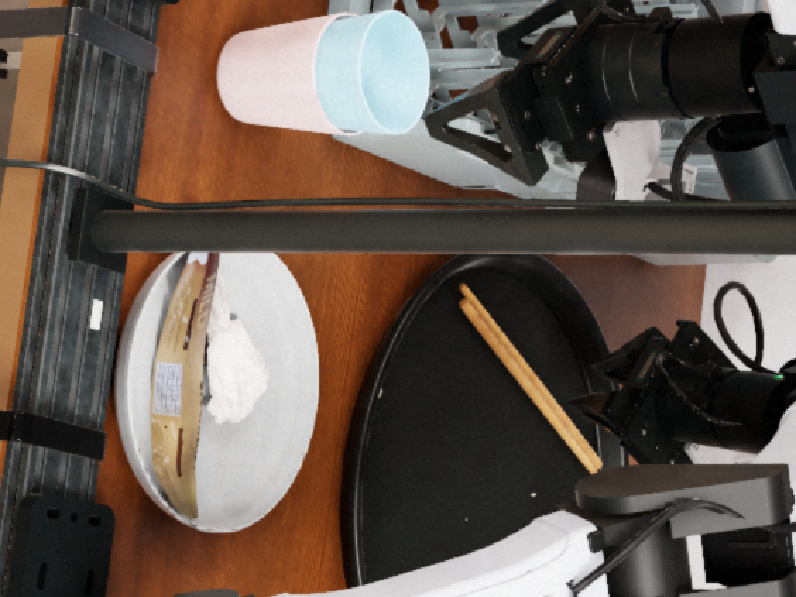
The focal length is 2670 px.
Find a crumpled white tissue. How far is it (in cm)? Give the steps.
Position in the image: (243, 371)
Edges: (237, 421), (239, 320)
Span in the image = sqrt((239 - 237)**2 + (421 - 320)**2) = 101 px
Real span ~ 6.3 cm
Distance = focal length * real span / span in the image = 2670 * 6.3 / 101 = 166.5 cm
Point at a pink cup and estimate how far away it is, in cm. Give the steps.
Position in the image: (268, 83)
Edges: (285, 24), (290, 128)
Span in the image = sqrt((290 - 285)**2 + (128 - 24)**2) = 104 px
Real span ~ 6.4 cm
Distance = focal length * real span / span in the image = 2670 * 6.4 / 104 = 164.3 cm
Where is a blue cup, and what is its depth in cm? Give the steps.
Position in the image: (350, 55)
Edges: (372, 13), (372, 132)
Span in the image = 132 - 13 = 119 px
Real span ~ 7.2 cm
Distance = focal length * real span / span in the image = 2670 * 7.2 / 119 = 161.5 cm
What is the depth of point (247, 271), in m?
1.691
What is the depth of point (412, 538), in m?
1.857
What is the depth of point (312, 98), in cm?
162.3
